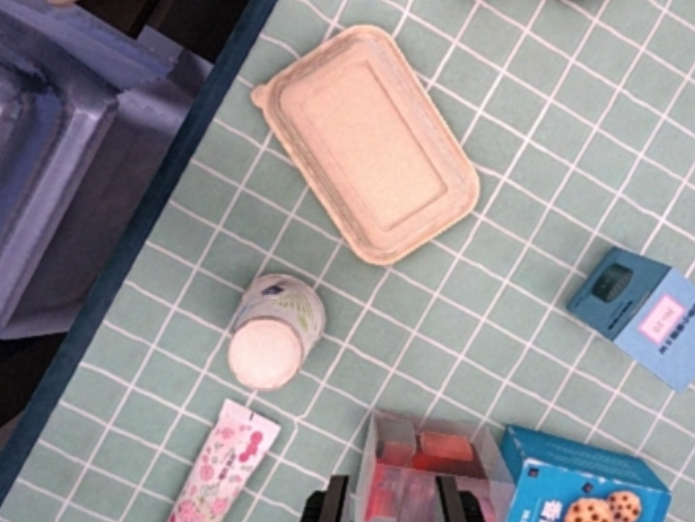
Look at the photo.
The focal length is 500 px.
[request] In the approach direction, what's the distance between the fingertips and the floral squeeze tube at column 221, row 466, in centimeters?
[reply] 25.3 cm
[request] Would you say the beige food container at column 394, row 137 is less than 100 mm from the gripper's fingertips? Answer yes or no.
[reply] no
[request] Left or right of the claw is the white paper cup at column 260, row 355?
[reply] left
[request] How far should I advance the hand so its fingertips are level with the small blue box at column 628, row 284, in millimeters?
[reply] 220 mm
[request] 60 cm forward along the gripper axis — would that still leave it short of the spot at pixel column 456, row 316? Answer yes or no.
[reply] no
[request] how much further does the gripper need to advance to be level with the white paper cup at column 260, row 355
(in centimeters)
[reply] 18.2 cm
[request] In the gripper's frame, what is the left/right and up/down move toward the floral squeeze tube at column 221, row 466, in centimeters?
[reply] 14.5 cm to the left, 11.4 cm down
